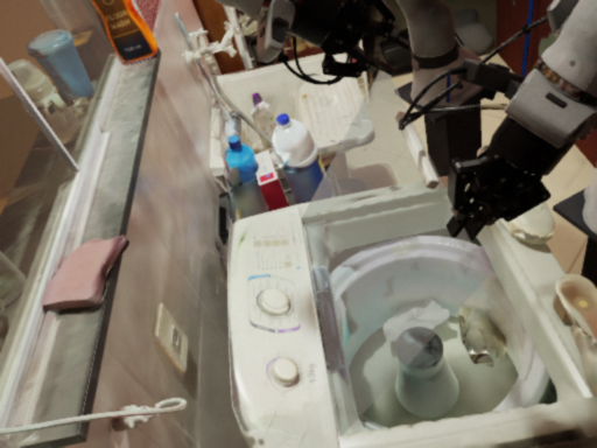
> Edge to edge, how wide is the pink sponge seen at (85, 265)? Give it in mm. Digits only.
118
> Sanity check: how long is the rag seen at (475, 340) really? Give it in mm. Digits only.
148
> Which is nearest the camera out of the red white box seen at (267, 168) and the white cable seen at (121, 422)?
white cable
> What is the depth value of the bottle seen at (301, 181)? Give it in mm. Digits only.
1320
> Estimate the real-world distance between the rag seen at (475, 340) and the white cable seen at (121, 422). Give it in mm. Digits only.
850
